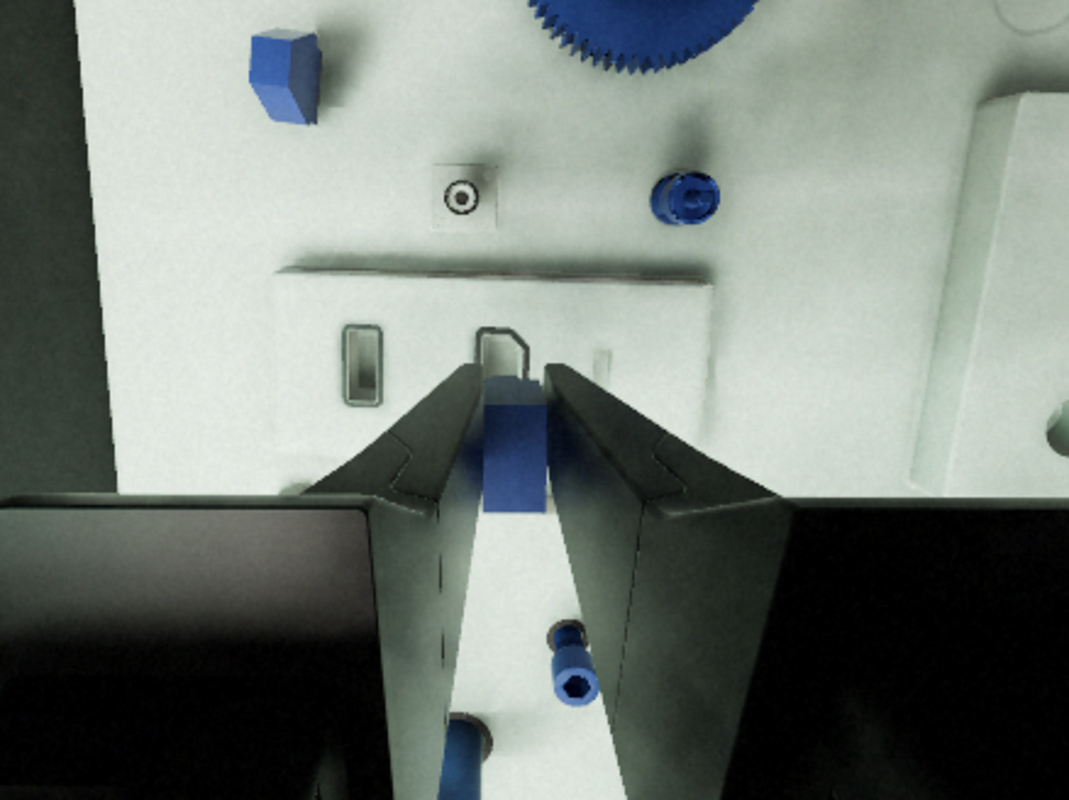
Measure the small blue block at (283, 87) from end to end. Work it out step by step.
Real size: about 2.0 cm
Opposite edges: (281, 121), (287, 29)
Size in the image = sqrt((287 - 281)^2 + (121 - 29)^2) = 92 px
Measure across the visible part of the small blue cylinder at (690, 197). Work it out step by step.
Real size: about 1.7 cm
Opposite edges: (649, 202), (719, 195)
Size in the image = sqrt((719 - 649)^2 + (202 - 195)^2) = 70 px
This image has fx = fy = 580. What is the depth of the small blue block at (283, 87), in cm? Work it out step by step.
Distance from the camera = focal length * real size / size in the image = 580 * 2.0 / 92 = 12.6 cm
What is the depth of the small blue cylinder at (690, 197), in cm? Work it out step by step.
Distance from the camera = focal length * real size / size in the image = 580 * 1.7 / 70 = 14.1 cm
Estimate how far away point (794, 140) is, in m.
0.151
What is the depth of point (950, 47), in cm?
14.6
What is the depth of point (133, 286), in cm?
16.2
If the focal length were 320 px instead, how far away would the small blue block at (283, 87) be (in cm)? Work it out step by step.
Distance from the camera = focal length * real size / size in the image = 320 * 2.0 / 92 = 7.0 cm
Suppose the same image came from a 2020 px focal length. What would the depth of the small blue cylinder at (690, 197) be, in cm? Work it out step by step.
Distance from the camera = focal length * real size / size in the image = 2020 * 1.7 / 70 = 49.1 cm
